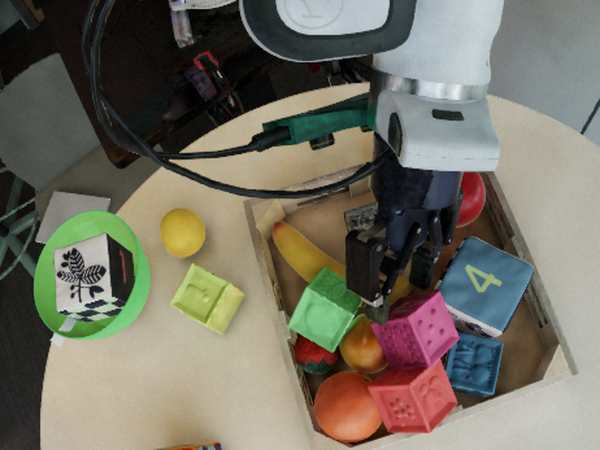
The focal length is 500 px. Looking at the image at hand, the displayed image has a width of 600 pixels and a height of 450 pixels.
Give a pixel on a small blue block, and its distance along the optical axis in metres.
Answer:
[465,355], 0.457 metres

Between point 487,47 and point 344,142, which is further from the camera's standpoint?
point 344,142

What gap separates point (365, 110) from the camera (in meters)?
0.389

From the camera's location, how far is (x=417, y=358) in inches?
17.21

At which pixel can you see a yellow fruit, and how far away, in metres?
(185, 235), 0.577 metres

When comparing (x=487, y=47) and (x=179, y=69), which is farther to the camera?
(x=179, y=69)

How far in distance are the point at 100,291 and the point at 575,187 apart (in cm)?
57.8

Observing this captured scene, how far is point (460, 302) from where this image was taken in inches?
17.91

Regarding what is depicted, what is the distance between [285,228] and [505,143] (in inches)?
11.92

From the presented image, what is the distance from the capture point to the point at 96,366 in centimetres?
58.5

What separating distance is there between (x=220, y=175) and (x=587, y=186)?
47.6 cm

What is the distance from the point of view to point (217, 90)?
76.7 centimetres

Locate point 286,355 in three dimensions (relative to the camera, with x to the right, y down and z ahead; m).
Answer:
(-0.016, 0.131, 0.493)

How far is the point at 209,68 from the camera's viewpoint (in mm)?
737

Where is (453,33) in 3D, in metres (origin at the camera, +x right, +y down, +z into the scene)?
(0.094, -0.127, 0.298)

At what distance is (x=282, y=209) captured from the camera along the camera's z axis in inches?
23.41

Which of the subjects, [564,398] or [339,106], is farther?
[564,398]

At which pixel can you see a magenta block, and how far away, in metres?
[418, 337], 0.427 metres

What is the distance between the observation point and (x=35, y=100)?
1.332 meters
